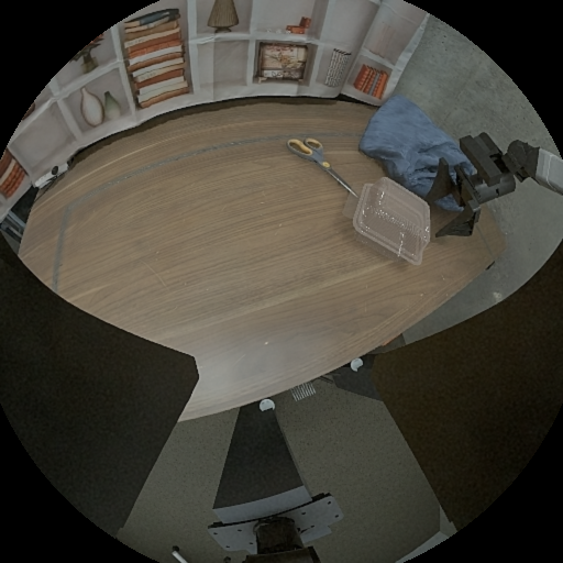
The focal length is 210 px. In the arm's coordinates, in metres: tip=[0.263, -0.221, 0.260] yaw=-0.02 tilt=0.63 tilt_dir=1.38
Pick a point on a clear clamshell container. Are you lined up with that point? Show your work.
Clear clamshell container: pixel (386, 205)
Going straight down, the gripper lands at: (264, 360)
Offset right in the picture ≈ 0.158 m
Offset up in the picture ≈ 0.195 m
Picture right, in the arm's axes = (cos(yaw), sin(yaw)) = (cos(-0.02), sin(-0.02)) = (1.000, -0.020)
Picture up, in the arm's axes = (-sin(yaw), cos(yaw)) = (0.020, 1.000)
Move = offset right · picture right + offset up · picture up = 0.158 · (1.000, -0.020) + 0.195 · (0.020, 1.000) = (0.162, 0.192) m
Target = tip + move = (0.263, -0.221) + (0.162, 0.192) = (0.425, -0.029) m
Distance to move = √(0.162² + 0.192²) = 0.251 m
Lined up (within 0.02 m)? 0.251 ≥ 0.02, so no
